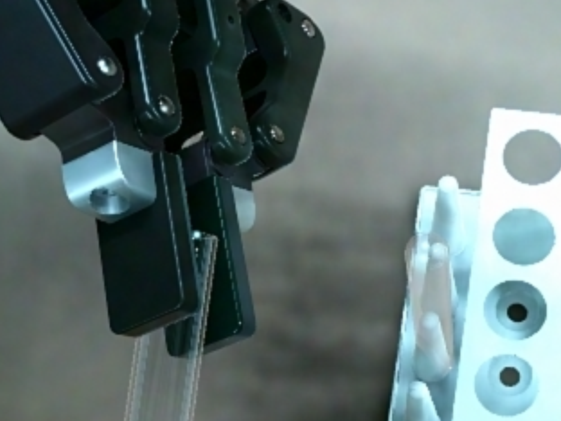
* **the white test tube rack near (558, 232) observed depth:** 23.3 in
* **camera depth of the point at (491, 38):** 28.7 in
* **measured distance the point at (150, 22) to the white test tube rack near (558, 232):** 10.9 in
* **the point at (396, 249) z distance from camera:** 27.5 in
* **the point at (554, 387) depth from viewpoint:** 22.4 in
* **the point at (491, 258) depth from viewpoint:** 23.2 in
